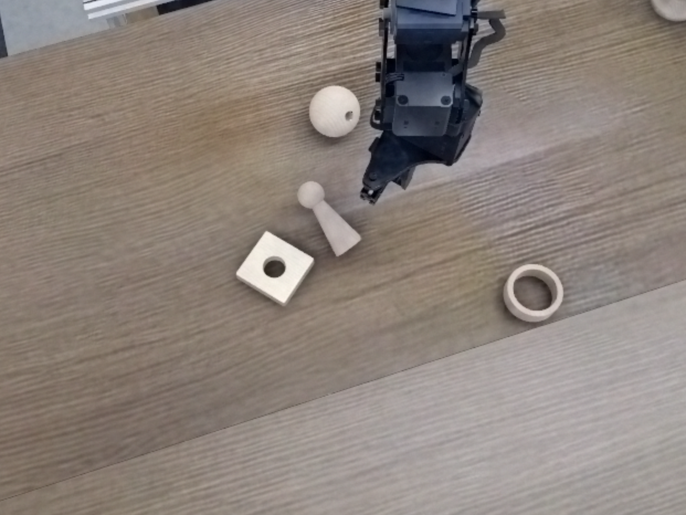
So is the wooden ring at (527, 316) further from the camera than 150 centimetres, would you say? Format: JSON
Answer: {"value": false}
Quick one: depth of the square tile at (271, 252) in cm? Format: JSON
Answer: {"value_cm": 62.4}
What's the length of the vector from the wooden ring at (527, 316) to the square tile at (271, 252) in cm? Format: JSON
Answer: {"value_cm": 19.6}
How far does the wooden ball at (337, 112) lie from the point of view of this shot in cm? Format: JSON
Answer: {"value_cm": 63.4}
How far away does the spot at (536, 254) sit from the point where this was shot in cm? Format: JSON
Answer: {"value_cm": 63.8}
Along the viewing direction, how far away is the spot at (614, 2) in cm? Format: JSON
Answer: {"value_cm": 71.8}
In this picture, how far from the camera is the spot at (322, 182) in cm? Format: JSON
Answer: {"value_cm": 65.5}
